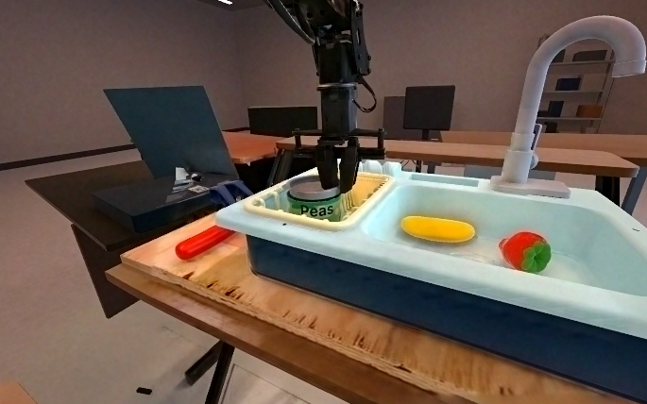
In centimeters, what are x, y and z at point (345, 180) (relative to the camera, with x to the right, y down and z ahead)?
(2.3, -2.3, 28.9)

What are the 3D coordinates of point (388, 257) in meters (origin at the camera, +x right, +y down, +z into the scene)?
(0.050, 0.042, 0.210)

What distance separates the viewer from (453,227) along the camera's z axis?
12.76 inches

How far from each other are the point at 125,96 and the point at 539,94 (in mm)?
1081

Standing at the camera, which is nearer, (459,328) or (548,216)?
(459,328)

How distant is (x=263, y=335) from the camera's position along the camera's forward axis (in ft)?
0.868

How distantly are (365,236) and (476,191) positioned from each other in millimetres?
191

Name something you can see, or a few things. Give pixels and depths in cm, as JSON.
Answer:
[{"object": "red strawberry", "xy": [524, 251], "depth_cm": 25.9}, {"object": "yellow dish rack", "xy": [366, 190], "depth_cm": 38.6}, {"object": "gray faucet", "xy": [516, 163], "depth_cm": 33.2}, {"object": "yellow banana", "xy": [417, 227], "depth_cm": 33.8}, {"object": "black case", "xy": [200, 147], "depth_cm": 90.5}]

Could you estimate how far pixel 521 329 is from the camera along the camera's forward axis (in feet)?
0.633

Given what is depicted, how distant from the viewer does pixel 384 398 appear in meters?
0.206

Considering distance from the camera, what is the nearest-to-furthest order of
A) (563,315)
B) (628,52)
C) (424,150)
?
(563,315), (628,52), (424,150)

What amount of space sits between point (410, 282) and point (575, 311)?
101mm

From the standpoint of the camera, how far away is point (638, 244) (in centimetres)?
21.6

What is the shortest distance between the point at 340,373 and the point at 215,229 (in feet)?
0.839

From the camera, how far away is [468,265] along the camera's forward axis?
196 millimetres

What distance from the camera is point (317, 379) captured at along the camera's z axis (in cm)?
22.6

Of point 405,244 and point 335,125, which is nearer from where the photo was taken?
point 335,125

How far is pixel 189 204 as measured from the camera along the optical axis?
28.77 inches
